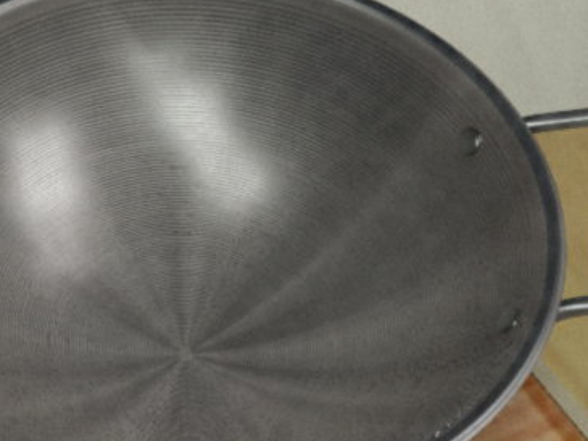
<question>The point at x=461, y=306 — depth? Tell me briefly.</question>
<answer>Somewhere near 395 millimetres.</answer>
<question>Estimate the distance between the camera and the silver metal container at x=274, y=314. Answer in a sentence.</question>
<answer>The silver metal container at x=274, y=314 sits about 410 millimetres away.</answer>
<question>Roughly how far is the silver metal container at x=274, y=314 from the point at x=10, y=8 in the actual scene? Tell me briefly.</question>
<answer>59 millimetres or so.</answer>
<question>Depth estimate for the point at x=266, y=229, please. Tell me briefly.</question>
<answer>Around 417 millimetres.</answer>
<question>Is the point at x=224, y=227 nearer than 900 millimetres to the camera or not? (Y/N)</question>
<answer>Y</answer>
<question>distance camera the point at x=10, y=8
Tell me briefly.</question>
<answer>Maybe 408 millimetres.</answer>
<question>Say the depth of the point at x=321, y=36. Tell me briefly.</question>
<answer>Approximately 416 millimetres.</answer>
